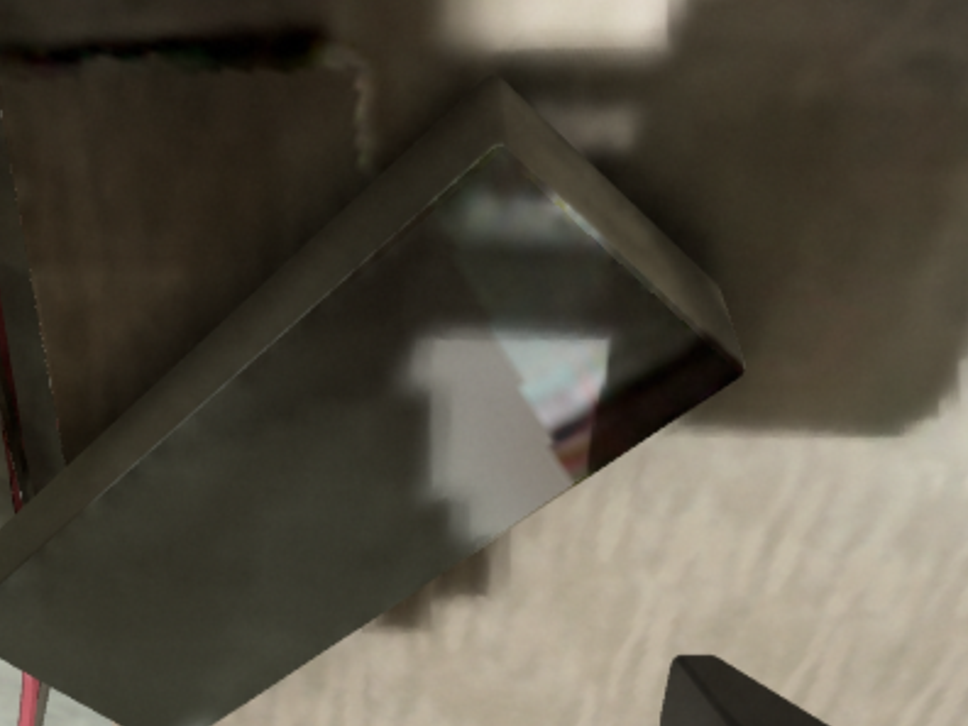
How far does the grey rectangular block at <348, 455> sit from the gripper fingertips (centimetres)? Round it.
About 4 centimetres from the grey rectangular block at <348, 455>.
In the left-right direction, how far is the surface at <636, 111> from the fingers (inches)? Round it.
It comes to 2 inches right.
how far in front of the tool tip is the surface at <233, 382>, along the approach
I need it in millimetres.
Looks like 36 millimetres.
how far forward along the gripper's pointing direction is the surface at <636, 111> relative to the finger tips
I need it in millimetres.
The surface at <636, 111> is 45 millimetres ahead.
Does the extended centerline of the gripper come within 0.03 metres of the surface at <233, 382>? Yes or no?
Yes
